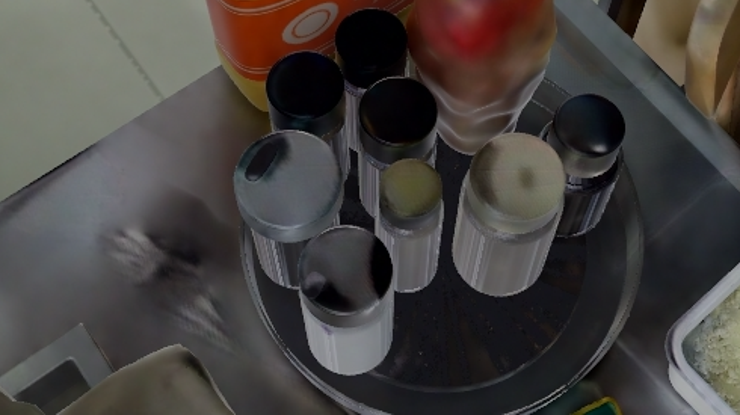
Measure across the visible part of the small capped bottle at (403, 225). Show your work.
Physical size ≈ 3.2 cm
Edges: (376, 225), (442, 225)
Size in pixels = 442 - 376 = 66 px
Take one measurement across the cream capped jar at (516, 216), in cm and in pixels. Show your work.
Physical size ≈ 4.8 cm
Edges: (459, 197), (555, 230)
Size in pixels = sqrt((555 - 459)^2 + (230 - 197)^2) = 102 px
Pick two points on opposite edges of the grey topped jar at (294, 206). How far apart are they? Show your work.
Physical size ≈ 4.8 cm
Edges: (249, 224), (344, 187)
Size in pixels = sqrt((344 - 249)^2 + (224 - 187)^2) = 102 px
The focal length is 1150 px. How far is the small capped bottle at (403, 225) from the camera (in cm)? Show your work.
Distance from the camera = focal length * physical size / size in pixels = 1150 * 3.2 / 66 = 55.8 cm
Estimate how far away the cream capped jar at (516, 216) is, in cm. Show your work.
Distance from the camera = focal length * physical size / size in pixels = 1150 * 4.8 / 102 = 54.1 cm
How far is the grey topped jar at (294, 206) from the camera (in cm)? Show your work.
Distance from the camera = focal length * physical size / size in pixels = 1150 * 4.8 / 102 = 54.1 cm
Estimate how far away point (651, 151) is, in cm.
66.6
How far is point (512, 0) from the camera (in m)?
0.54
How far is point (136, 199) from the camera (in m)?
0.66
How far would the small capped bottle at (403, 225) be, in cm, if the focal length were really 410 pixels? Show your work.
Distance from the camera = focal length * physical size / size in pixels = 410 * 3.2 / 66 = 19.9 cm
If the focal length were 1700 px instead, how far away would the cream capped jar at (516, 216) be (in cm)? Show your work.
Distance from the camera = focal length * physical size / size in pixels = 1700 * 4.8 / 102 = 80.0 cm
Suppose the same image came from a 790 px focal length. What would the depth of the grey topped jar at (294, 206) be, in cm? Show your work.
Distance from the camera = focal length * physical size / size in pixels = 790 * 4.8 / 102 = 37.2 cm
